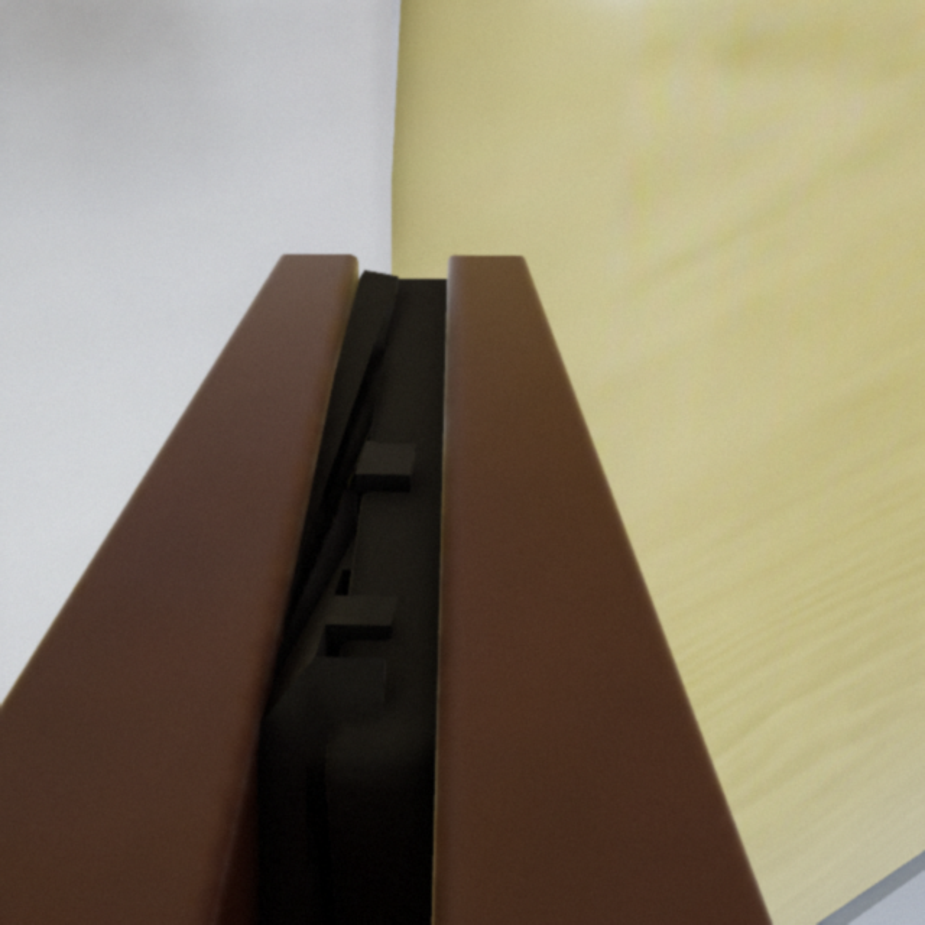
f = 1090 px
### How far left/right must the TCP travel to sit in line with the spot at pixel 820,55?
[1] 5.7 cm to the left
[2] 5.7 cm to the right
[2] 5.7 cm to the right

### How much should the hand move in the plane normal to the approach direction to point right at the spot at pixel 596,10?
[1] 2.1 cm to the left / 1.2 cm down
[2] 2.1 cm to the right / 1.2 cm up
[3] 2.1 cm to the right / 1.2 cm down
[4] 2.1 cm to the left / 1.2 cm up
[2] 2.1 cm to the right / 1.2 cm up

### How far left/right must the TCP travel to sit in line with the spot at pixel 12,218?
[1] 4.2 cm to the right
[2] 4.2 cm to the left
[2] 4.2 cm to the left

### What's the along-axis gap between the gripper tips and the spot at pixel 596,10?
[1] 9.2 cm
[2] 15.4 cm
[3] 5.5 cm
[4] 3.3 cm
[1] 9.2 cm

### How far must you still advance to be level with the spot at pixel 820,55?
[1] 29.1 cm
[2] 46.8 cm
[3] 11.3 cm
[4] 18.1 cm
[3] 11.3 cm

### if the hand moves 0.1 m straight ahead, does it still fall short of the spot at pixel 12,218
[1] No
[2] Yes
[1] No

